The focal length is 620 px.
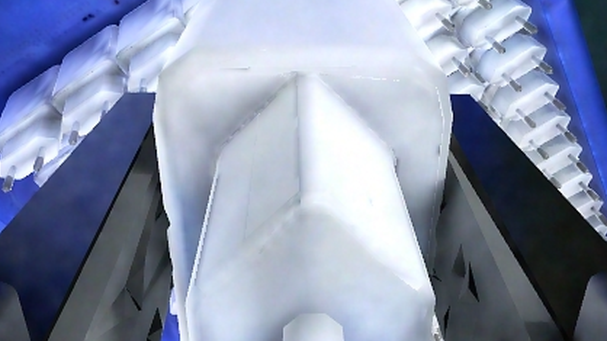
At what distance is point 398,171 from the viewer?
0.052m

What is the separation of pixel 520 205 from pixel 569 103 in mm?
355

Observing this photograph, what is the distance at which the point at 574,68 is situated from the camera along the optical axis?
0.346 meters

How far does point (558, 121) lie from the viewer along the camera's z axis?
36.6 centimetres

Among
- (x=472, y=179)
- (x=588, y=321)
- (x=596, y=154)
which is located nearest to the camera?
(x=588, y=321)

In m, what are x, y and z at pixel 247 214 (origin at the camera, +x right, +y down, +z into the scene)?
(-0.003, 0.002, 0.035)

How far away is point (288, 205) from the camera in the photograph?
32 millimetres

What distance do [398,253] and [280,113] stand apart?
0.049 ft

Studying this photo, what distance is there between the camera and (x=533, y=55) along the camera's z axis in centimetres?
33.7

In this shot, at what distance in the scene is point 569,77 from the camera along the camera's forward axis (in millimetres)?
348

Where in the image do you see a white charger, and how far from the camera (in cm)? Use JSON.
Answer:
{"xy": [299, 280], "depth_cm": 3.3}

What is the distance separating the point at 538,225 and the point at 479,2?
0.923ft

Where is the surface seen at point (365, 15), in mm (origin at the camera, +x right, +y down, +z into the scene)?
(6, -15, 59)

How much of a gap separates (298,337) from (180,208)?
0.076 feet

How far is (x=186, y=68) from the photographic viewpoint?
48mm

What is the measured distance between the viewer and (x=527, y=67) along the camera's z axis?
13.45 inches

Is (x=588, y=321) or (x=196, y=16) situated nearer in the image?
(x=588, y=321)

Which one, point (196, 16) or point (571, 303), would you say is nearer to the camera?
point (571, 303)
